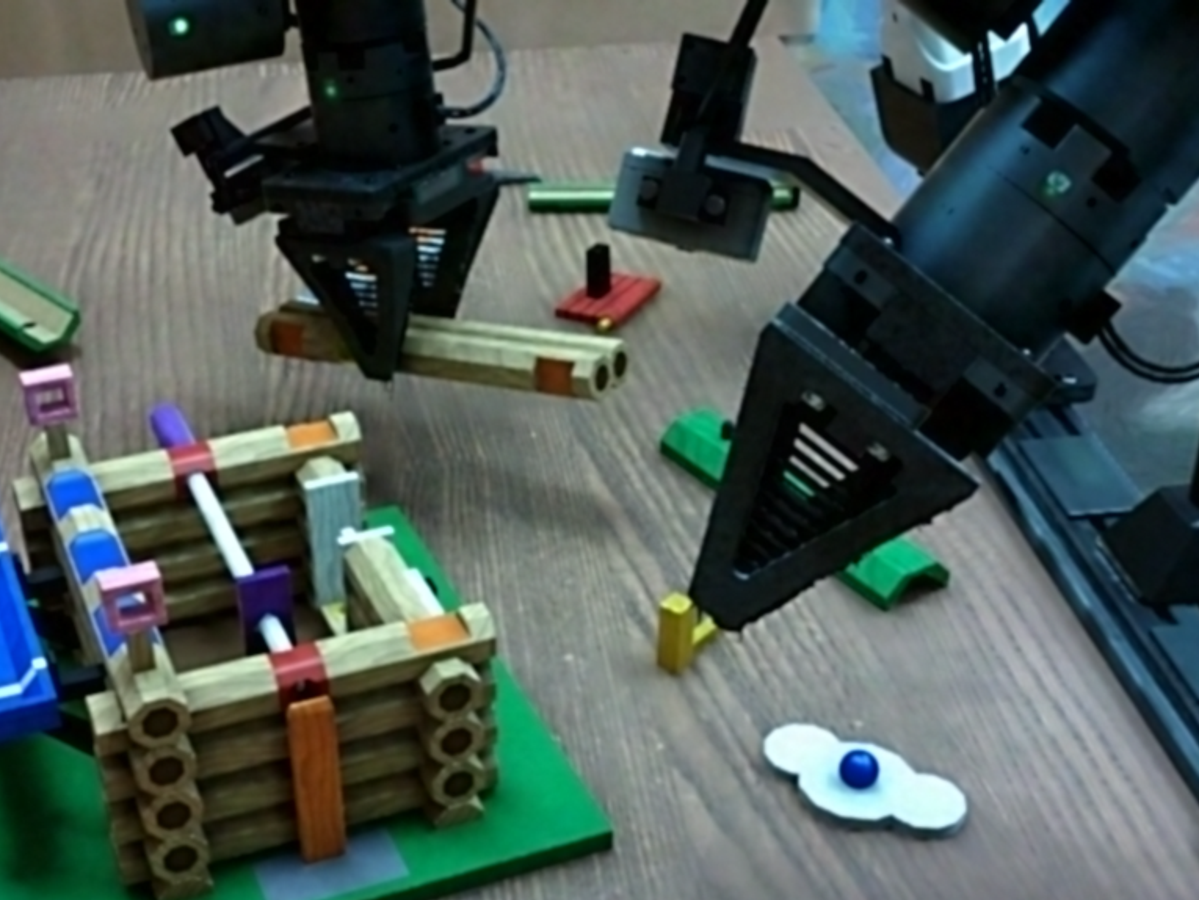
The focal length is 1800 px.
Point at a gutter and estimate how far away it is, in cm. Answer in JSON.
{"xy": [16, 689], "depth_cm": 63.0}
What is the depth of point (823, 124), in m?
1.30
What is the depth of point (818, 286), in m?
0.48
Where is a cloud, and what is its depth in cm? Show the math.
Position in the image: (811, 770)
Edges: (765, 756), (963, 820)
Size in the image = sqrt((963 - 765)^2 + (820 - 756)^2) = 208 px
Physical size ≈ 7.9 cm
Distance from the camera = focal length * physical size / size in the image = 1800 * 7.9 / 208 = 68.4 cm
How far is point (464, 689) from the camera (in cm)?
63.8
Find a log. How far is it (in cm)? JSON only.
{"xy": [212, 689], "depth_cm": 61.5}
